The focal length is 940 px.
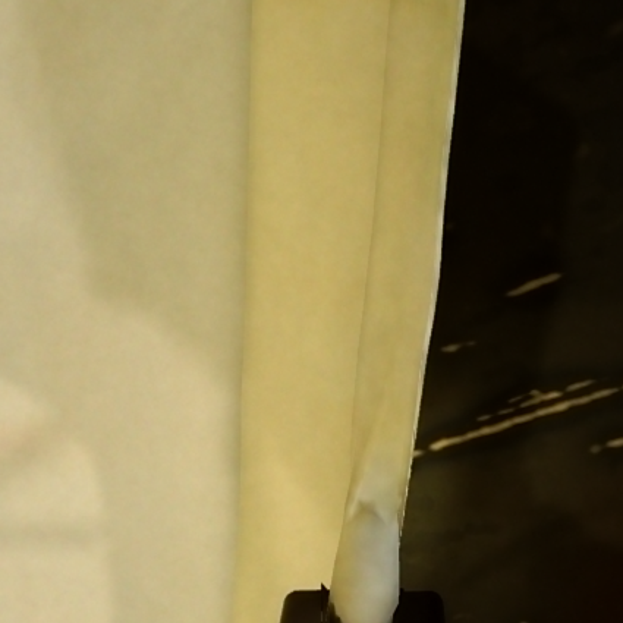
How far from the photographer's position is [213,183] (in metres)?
0.194

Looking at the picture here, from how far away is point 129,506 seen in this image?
219mm

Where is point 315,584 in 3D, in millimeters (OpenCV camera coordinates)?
(1, 58, 195)

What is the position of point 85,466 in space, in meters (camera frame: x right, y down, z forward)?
(-0.051, 0.036, 0.216)

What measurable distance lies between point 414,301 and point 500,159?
72 millimetres

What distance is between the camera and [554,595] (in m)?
0.220

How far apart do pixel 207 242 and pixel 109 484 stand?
62 millimetres

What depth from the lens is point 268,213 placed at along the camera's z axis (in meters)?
0.188

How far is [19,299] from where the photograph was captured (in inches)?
8.07

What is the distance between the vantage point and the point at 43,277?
20.3 centimetres

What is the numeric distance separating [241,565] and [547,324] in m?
0.090

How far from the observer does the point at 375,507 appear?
0.433ft

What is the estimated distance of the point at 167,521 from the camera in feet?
0.718

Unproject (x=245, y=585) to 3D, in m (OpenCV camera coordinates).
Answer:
(-0.016, 0.064, 0.217)

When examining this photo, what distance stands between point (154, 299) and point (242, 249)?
0.022 m

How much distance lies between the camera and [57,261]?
0.663ft

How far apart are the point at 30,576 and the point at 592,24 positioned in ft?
0.573

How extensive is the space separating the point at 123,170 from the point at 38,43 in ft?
0.091
